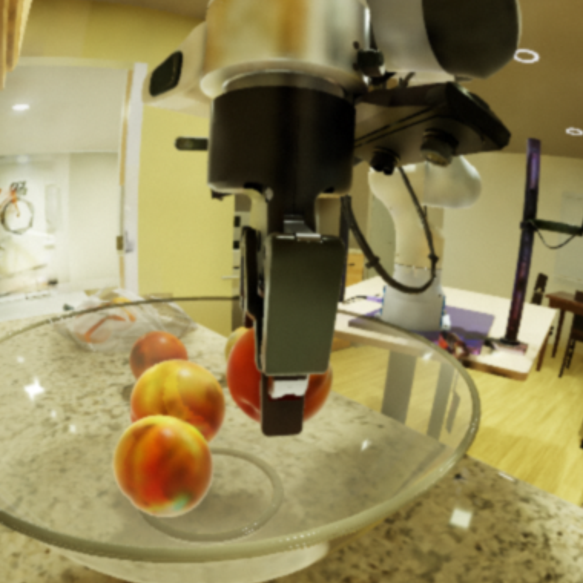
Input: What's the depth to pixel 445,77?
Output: 53 cm
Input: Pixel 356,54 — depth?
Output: 16 cm
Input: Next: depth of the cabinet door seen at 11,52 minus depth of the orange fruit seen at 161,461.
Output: 29 cm
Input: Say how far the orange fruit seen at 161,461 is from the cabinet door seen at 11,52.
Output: 72 cm
